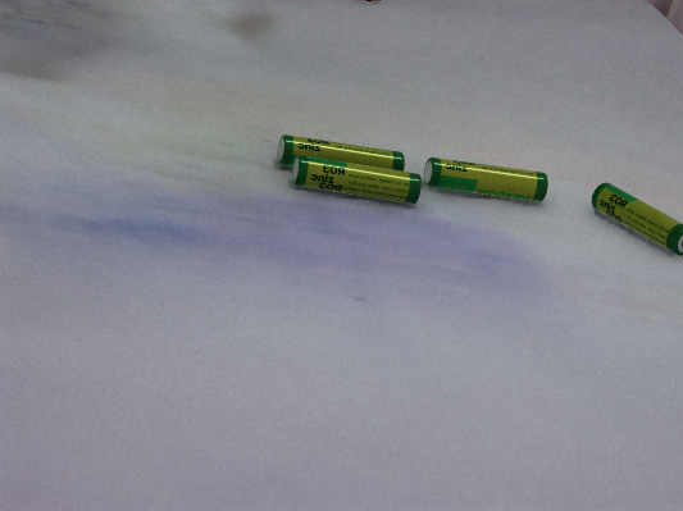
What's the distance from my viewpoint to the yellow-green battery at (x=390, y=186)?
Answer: It's roughly 110.8 cm from the lens.
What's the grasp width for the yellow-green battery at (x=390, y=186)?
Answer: Around 1.0 cm, I'd say.
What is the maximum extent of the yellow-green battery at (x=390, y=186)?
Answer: 4.4 cm or so.
